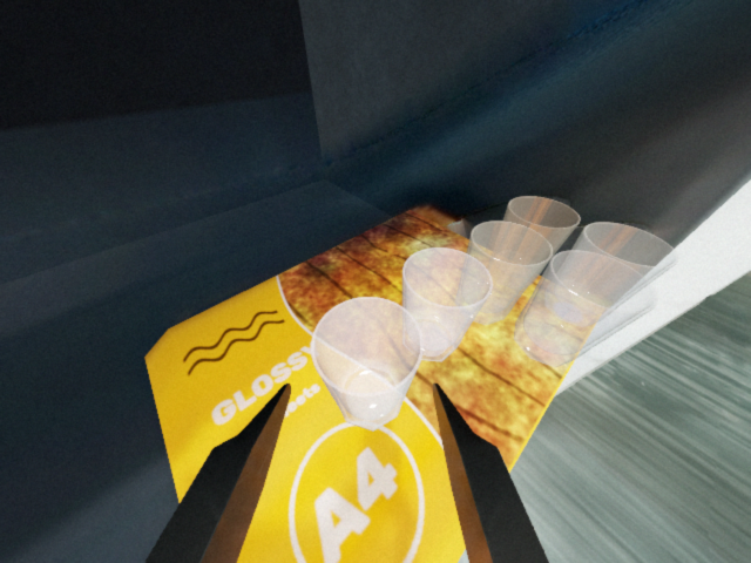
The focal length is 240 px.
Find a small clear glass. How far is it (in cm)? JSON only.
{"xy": [434, 296], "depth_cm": 18.5}
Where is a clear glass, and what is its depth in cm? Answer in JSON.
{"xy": [353, 348], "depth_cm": 15.3}
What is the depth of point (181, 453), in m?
0.146
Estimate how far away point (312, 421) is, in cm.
14.9
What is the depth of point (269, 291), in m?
0.225
